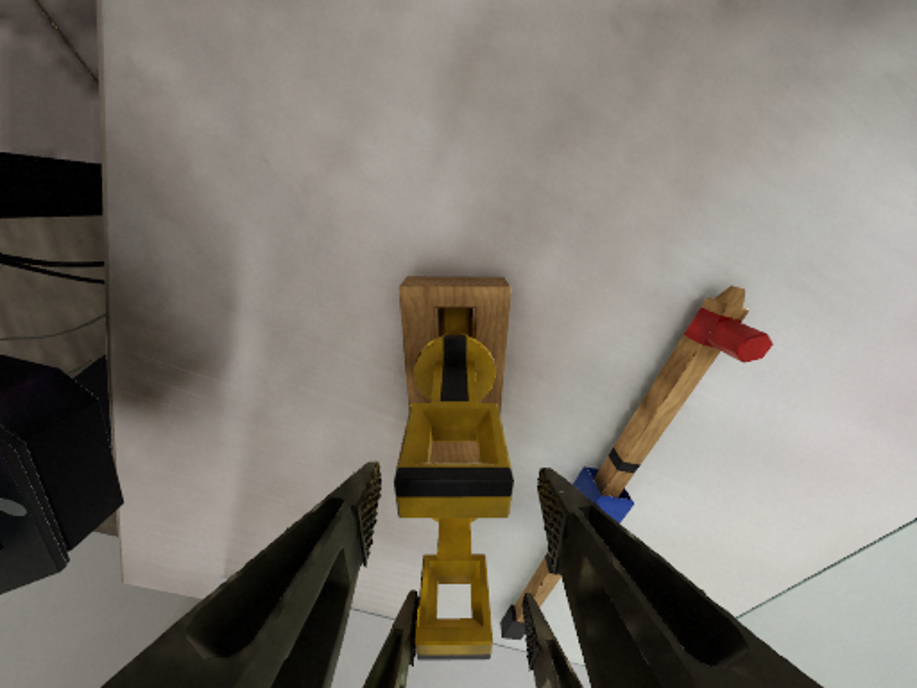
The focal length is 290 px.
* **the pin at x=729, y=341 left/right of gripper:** Right.
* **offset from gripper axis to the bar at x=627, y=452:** Right 13 cm; down 8 cm.
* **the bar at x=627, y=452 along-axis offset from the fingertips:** 9 cm.
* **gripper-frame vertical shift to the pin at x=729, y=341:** Up 2 cm.
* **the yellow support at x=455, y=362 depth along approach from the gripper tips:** 6 cm.
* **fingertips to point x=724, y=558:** 42 cm.
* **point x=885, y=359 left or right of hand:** Right.
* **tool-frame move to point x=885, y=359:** Right 32 cm; down 1 cm; forward 12 cm.
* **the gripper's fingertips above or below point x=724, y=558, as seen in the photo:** Above.
